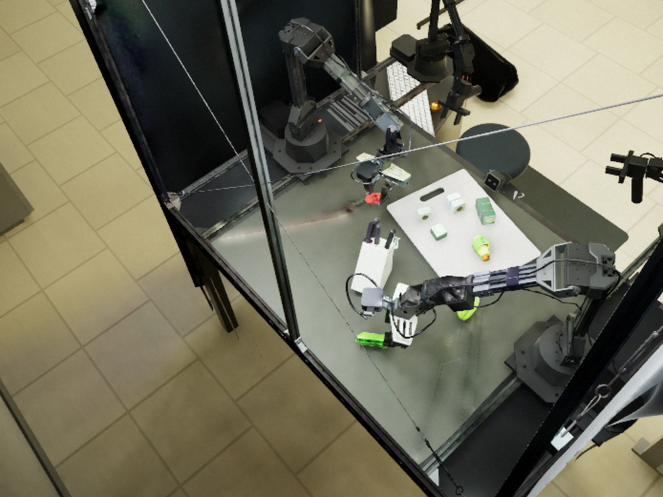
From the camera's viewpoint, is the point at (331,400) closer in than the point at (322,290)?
no
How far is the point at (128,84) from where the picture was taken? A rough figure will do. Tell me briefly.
The camera depth at the point at (128,84) is 1.5 m.
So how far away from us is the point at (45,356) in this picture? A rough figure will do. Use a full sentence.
The estimated depth of the point at (45,356) from the camera is 2.4 m.
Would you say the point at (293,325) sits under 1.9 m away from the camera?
yes
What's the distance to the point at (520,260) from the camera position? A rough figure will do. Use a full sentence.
By my estimate, the point at (520,260) is 1.7 m from the camera.
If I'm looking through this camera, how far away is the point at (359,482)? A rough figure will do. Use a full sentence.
The distance between the camera and the point at (359,482) comes out to 2.1 m.
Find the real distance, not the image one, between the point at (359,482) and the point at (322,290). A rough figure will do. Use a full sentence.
Measured point to point, the point at (359,482) and the point at (322,290) are 0.8 m apart.
